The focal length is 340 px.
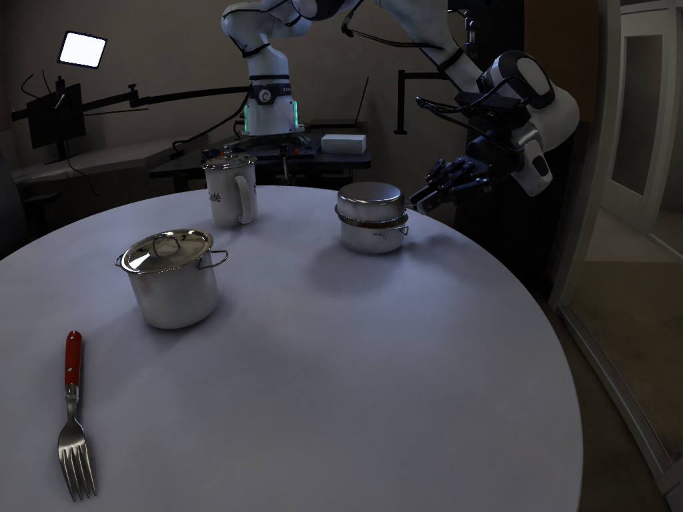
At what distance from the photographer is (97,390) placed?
223mm

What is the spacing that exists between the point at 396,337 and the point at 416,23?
0.50m

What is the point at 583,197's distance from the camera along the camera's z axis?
1.23 m

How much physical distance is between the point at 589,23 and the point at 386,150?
4.228 feet

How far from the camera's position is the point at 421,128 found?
1.81m

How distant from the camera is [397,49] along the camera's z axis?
1610 mm

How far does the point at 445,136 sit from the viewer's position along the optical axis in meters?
1.83

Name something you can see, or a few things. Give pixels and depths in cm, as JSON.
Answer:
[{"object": "white box", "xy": [356, 145], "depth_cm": 83.9}, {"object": "low steel pot", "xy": [363, 244], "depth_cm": 43.8}, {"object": "fork", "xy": [66, 443], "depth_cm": 16.0}, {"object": "white mug", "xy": [227, 193], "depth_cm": 50.1}]

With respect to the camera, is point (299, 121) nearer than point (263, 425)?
No

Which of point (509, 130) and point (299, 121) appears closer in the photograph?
point (509, 130)

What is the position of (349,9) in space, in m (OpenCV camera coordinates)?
(0.045, -1.341, 1.514)

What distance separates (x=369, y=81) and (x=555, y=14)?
1.07m

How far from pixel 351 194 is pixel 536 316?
0.27 metres

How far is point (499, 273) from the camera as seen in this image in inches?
15.59

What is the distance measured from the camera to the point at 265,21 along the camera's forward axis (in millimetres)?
723

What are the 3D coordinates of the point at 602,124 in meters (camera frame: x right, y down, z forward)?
(1.077, -0.543, 1.038)

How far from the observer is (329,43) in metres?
1.61

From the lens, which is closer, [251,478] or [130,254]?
[251,478]
